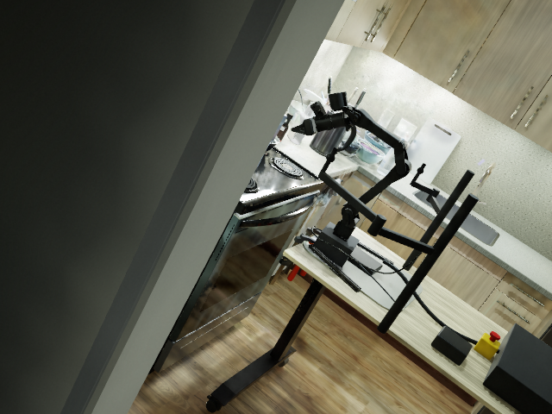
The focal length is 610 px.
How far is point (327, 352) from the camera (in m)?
3.348
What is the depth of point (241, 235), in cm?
233.6
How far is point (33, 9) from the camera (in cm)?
112.4
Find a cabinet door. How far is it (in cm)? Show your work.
Position in the image: (436, 40)
Endpoints: (420, 10), (481, 47)
Apparent size = √((481 − 420)² + (47 − 10)²) = 71 px
Real size ≈ 41.9 cm
Distance = focal length × real size / apparent size = 610 × 41.9 / 71 = 360.0 cm
